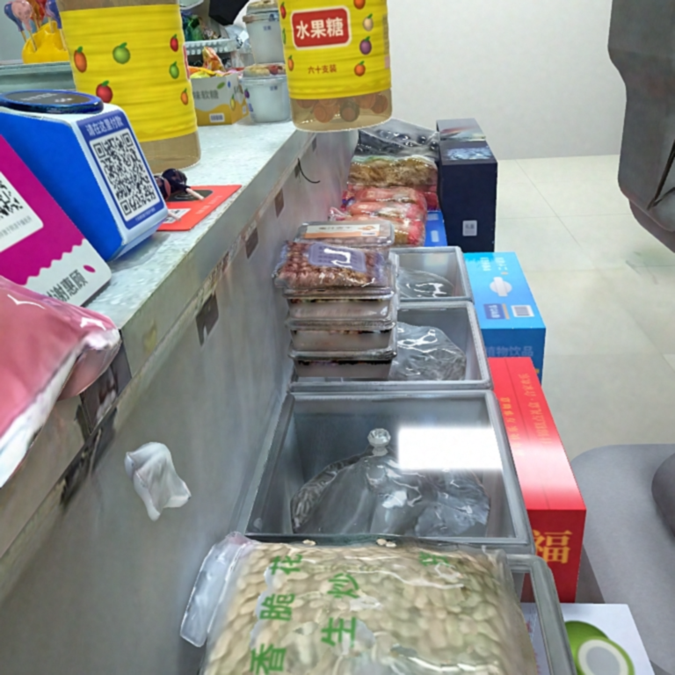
Checking: how far is the lollipop jar @ (351, 59) from my camera right now?
About 0.782 m

Checking: how far is the dark blue box @ (460, 128) from my camera right now?
About 2.243 m

Checking: how far is the stacked food containers @ (369, 301) from my camera right now?
About 0.886 m

Checking: how far is the stacked food container @ (373, 361) from my camera right now?
About 0.925 m

Checking: how far is the spot at (385, 452) from my camera right now?
About 0.772 m

Checking: how far is the spot at (662, 151) from my camera right now?
About 0.750 m

Tell me how far into the scene the spot at (667, 466) sits, measured from the camera.
About 1.105 m

The spot at (249, 663) — depth?
About 0.490 m

